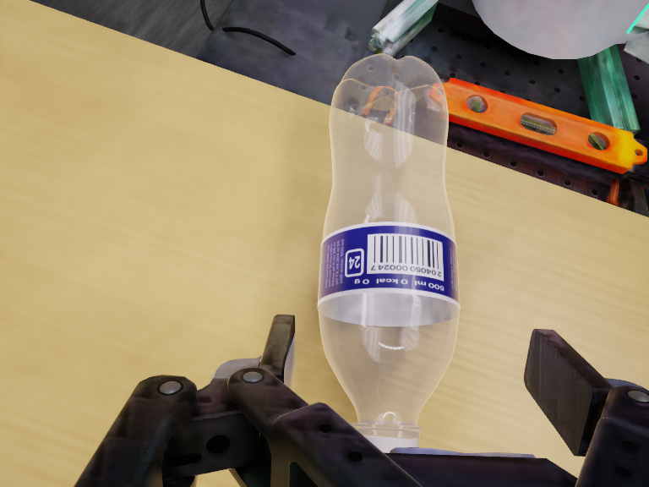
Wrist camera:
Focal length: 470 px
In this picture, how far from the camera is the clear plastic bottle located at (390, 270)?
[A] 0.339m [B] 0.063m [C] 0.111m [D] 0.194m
[D]
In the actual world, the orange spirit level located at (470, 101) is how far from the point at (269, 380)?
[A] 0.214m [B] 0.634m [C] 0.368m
[C]
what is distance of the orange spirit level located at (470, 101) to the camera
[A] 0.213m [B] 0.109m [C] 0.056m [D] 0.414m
[D]
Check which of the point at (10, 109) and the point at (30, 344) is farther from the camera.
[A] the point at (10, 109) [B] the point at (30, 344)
[A]
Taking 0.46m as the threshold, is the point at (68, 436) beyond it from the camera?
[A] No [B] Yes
[A]
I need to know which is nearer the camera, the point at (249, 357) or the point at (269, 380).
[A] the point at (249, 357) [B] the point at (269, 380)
[B]
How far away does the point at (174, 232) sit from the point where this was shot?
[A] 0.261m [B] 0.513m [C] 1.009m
[A]
